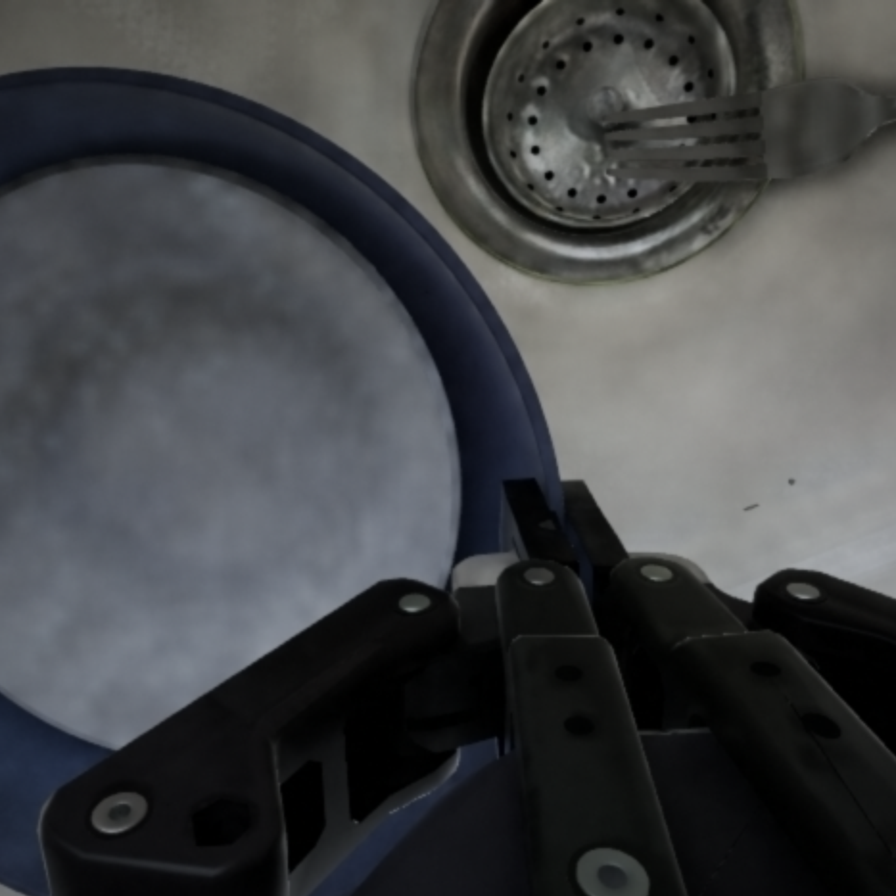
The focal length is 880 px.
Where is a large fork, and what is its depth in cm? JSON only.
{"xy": [827, 117], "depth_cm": 25.5}
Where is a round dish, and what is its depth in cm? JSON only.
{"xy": [273, 432], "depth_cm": 21.8}
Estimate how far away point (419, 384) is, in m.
0.182
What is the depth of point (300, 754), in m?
0.097
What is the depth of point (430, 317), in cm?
19.4
